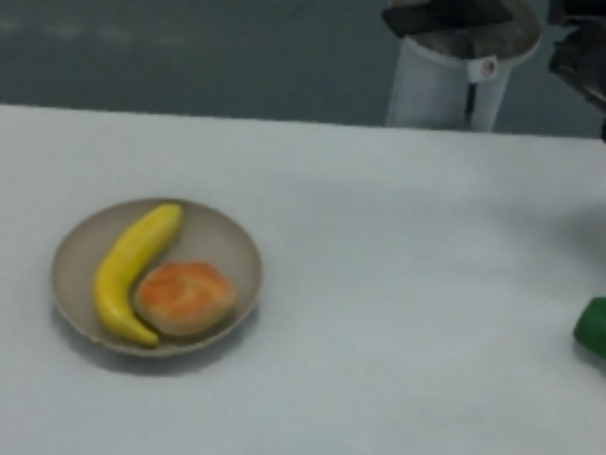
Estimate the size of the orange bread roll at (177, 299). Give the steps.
Actual size ≈ 10.3 cm
Edge pixels: (135, 299), (237, 299)
Size in the image = 237 − 135 = 102 px
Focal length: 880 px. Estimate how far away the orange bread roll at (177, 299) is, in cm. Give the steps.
Depth = focal length × actual size / size in the image = 880 × 10.3 / 102 = 88.9 cm
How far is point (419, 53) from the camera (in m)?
1.308
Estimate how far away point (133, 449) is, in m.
0.823
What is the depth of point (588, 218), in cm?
109.2
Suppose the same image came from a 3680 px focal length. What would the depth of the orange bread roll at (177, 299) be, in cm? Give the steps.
Depth = focal length × actual size / size in the image = 3680 × 10.3 / 102 = 371.6 cm
